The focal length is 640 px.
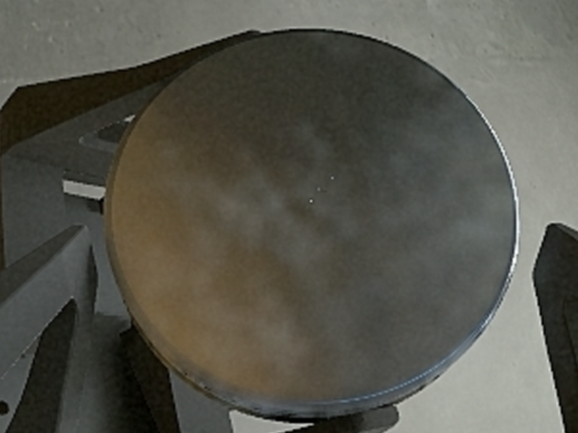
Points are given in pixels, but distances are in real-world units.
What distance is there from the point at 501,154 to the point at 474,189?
11mm

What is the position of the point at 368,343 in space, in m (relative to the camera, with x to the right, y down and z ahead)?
(0.014, 0.022, 0.111)

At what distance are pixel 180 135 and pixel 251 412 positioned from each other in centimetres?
5.6

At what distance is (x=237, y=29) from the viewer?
0.870m

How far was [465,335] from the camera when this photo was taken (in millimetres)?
112

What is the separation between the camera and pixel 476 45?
3.570ft

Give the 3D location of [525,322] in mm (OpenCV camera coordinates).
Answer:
(360, 163, 927)

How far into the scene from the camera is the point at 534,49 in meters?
1.166

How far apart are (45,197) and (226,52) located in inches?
2.78

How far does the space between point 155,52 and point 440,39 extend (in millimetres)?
508

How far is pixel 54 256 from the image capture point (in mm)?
98

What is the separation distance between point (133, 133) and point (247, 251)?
1.35 inches

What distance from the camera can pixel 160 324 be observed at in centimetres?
11.0

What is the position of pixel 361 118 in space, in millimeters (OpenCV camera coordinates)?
(15, -20, 130)

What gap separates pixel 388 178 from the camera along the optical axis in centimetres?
12.5

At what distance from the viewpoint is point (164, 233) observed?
0.386 ft

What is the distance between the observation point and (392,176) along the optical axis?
0.125 metres
